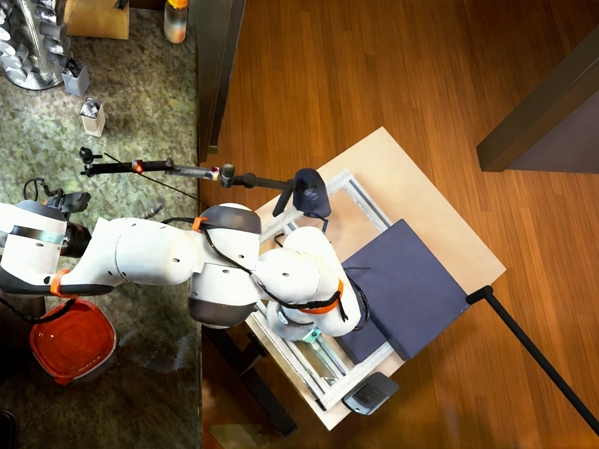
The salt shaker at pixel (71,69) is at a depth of 1.5 m.
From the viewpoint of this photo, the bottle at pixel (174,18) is 1.6 m away.
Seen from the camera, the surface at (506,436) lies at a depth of 2.5 m.
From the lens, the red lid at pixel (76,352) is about 1.3 m away.
